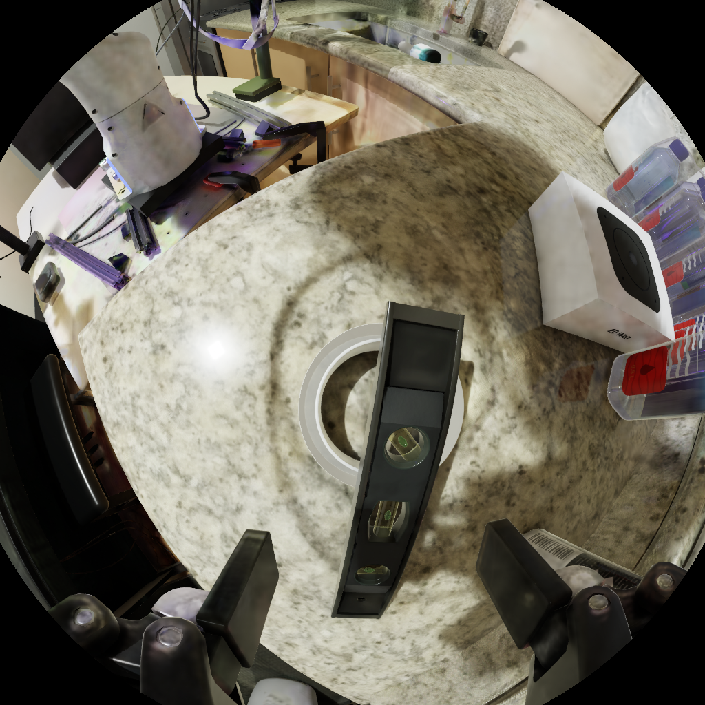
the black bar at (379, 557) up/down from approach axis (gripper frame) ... 6 centimeters down
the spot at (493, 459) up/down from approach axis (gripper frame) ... 2 centimeters down
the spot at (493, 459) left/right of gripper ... Right
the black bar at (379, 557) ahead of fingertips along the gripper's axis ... 6 centimeters
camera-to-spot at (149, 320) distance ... 18 centimeters
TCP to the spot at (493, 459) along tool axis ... 11 centimeters
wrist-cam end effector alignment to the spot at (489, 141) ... 17 centimeters right, 33 centimeters up
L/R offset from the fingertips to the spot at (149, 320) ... 17 centimeters left
